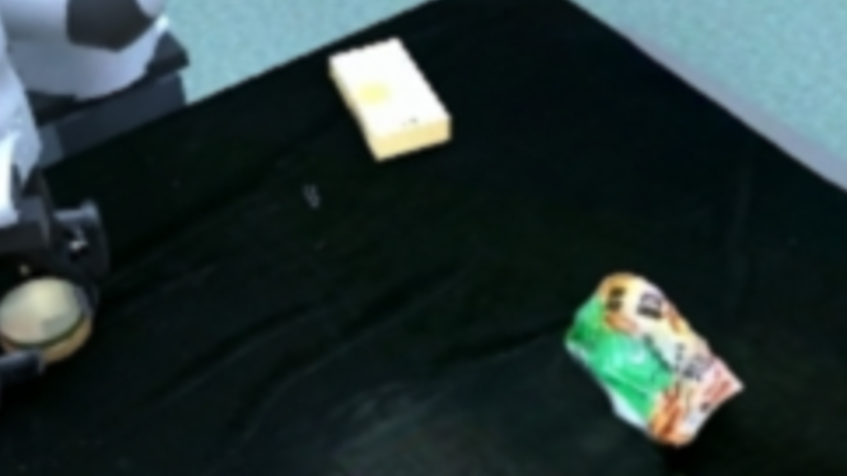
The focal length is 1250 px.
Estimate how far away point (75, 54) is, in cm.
121.6
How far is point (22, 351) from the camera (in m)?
0.987
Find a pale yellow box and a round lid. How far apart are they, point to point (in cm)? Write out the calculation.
Pale yellow box: at (372, 96), depth ≈ 118.8 cm
Round lid: at (33, 323), depth ≈ 101.7 cm
Gap in the image plane ≈ 35.5 cm
Depth gap = 118.8 - 101.7 = 17.1 cm
Straight-line distance = √(gap in the image plane² + depth gap²) = √(35.5² + 17.1²) = 39.4 cm
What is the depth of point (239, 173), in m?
1.166
